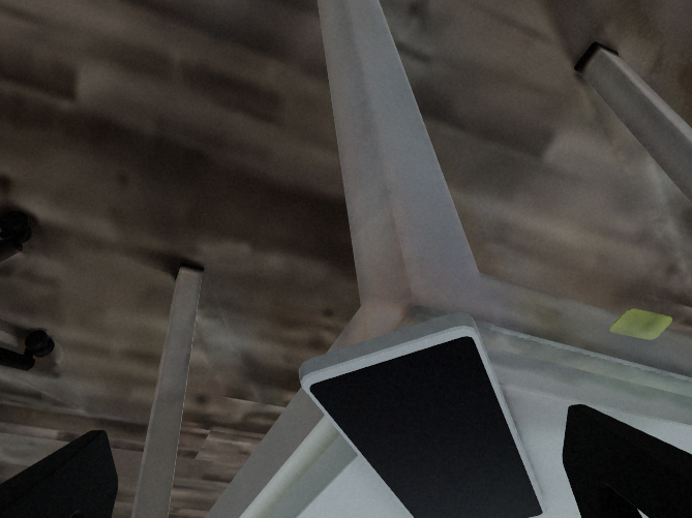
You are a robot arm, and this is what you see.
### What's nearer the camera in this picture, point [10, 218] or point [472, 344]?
point [472, 344]

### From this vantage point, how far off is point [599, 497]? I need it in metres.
0.100

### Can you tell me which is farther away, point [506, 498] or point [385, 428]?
point [506, 498]

